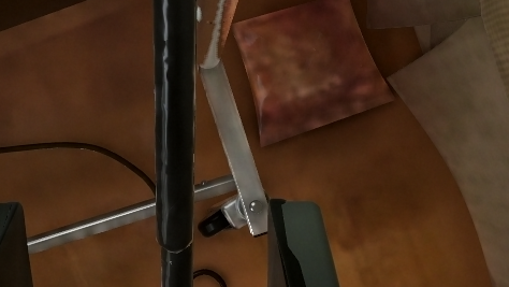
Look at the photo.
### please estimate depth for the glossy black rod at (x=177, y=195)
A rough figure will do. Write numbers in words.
Fourteen centimetres

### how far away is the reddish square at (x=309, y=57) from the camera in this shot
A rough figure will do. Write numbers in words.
Eighty-three centimetres

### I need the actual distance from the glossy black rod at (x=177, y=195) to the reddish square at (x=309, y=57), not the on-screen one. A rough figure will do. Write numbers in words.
Seventy-one centimetres

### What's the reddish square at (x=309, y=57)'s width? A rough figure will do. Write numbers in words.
Thirteen centimetres

